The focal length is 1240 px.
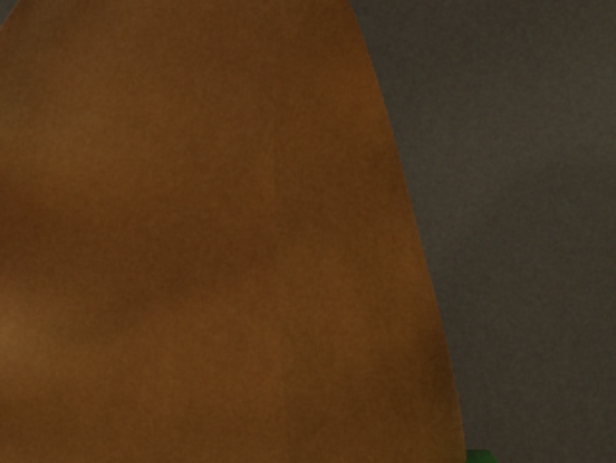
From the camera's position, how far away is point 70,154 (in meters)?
0.114

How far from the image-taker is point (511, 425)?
245 millimetres

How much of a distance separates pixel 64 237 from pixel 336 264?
2.8cm

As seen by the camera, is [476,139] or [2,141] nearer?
[2,141]

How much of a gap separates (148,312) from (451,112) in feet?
0.416

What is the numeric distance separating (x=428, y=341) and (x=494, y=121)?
0.340ft

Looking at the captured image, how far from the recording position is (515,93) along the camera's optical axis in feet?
0.755

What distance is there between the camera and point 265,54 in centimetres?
11.9

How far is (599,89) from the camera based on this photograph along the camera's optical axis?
0.228 meters

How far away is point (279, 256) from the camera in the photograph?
12.2cm

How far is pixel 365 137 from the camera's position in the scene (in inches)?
4.98

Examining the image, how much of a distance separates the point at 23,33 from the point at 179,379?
0.036m

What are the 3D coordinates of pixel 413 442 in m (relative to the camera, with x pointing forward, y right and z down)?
(0.134, 0.011, 0.022)

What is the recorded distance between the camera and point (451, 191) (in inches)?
9.30

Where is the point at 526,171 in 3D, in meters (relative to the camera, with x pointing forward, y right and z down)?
(0.233, 0.040, -0.011)

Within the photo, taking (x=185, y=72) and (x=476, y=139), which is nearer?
(x=185, y=72)
